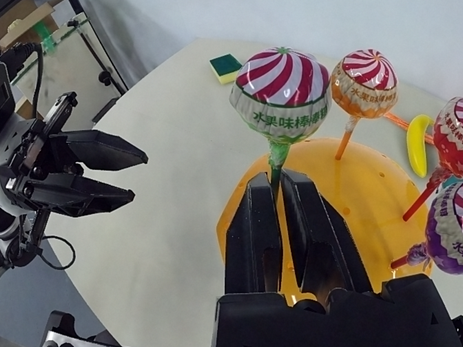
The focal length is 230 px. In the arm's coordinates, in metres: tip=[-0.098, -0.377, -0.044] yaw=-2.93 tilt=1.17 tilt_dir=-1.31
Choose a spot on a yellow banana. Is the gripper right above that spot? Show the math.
Yellow banana: pixel (415, 146)
Going straight down, the gripper lands at: (276, 199)
Offset right in the image ~ 0.266 m
Offset up in the image ~ 0.167 m
Image right, in the arm's axes = (cos(yaw), sin(yaw)) = (cos(-2.93), sin(-2.93)) = (-0.978, -0.210)
Image up, in the arm's axes = (-sin(yaw), cos(yaw)) = (0.210, -0.978)
Move = offset right * image right + offset up * image up = 0.266 * (-0.978, -0.210) + 0.167 * (0.210, -0.978) = (-0.225, -0.219) m
Target = tip + move = (-0.098, -0.377) + (-0.225, -0.219) = (-0.323, -0.596) m
Distance to move = sqrt((-0.225)**2 + (-0.219)**2) = 0.314 m
Lined up (within 0.02 m)? 0.314 >= 0.02, so no
